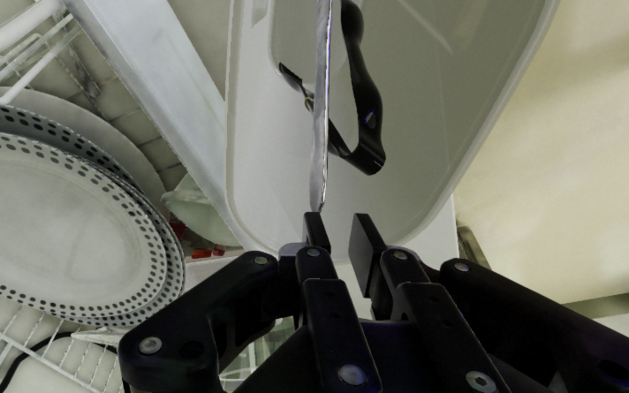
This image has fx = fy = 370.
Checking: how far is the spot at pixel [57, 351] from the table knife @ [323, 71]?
23.8 in.
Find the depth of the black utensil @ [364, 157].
8.2 in.
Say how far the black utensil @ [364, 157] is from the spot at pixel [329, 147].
1.2 in.
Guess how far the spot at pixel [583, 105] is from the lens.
54.0 in.
